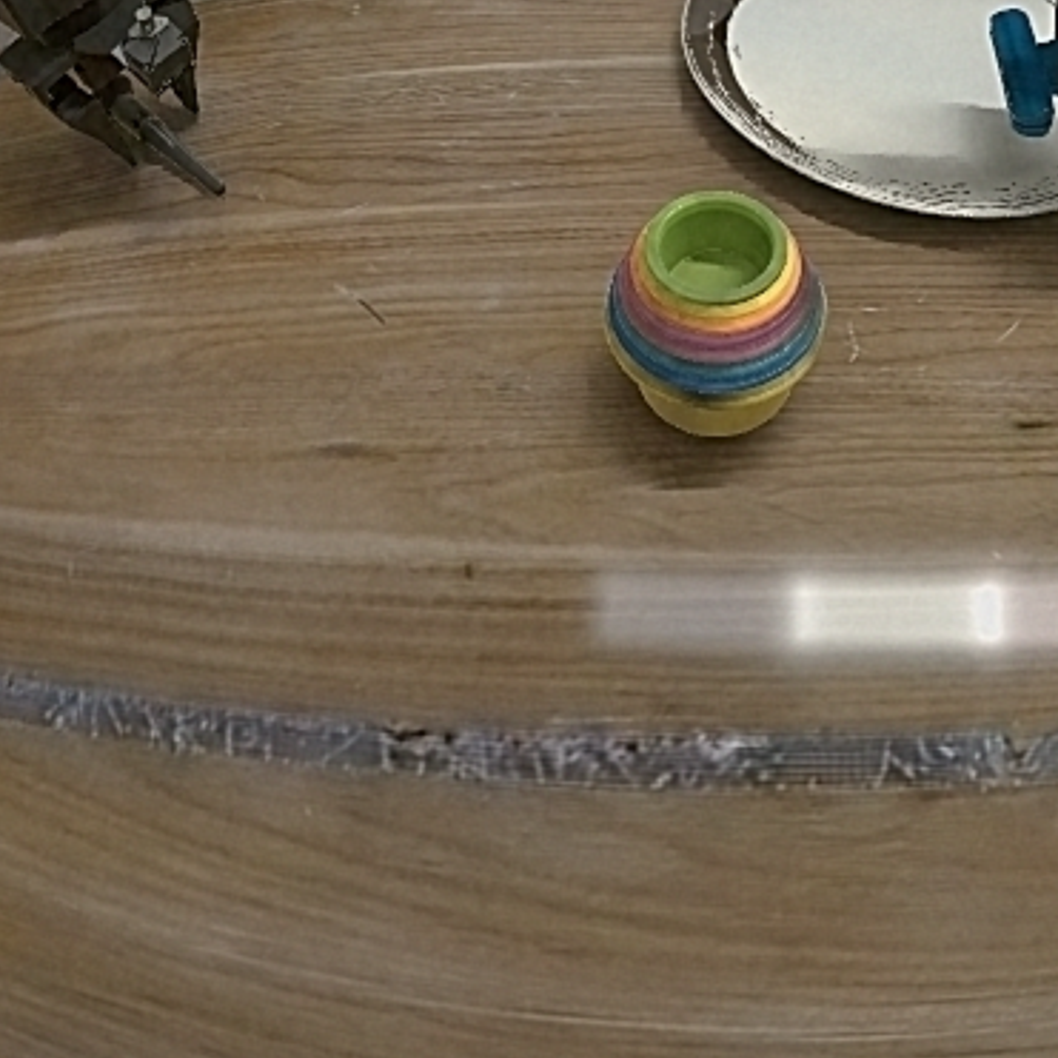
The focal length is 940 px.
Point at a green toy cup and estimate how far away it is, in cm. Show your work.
Pixel: (725, 240)
Opposite edges: (645, 249), (787, 249)
Apparent span = 787 - 645 = 142 px
True span ≈ 4.9 cm
Distance = focal length × true span / apparent span = 940 × 4.9 / 142 = 32.4 cm
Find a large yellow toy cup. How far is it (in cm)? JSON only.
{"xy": [700, 414], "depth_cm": 35.3}
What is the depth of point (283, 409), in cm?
40.7
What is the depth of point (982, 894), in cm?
28.2
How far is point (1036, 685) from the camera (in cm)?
31.3
